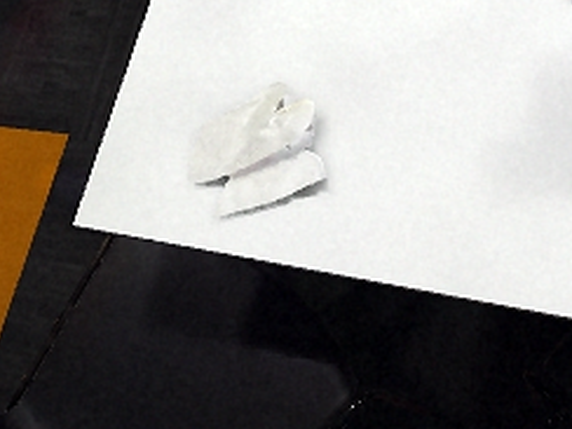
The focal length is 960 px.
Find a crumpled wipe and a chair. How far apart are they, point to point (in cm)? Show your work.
Crumpled wipe: pixel (249, 146), depth ≈ 107.0 cm
Chair: pixel (188, 336), depth ≈ 135.3 cm
Difference across the image ≈ 27.7 cm
Depth difference = 135.3 − 107.0 = 28.3 cm
Straight-line distance = √(difference across the image² + depth difference²) = √(27.7² + 28.3²) = 39.6 cm
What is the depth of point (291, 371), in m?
1.26
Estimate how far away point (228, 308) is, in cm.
134.6
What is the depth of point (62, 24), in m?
2.32
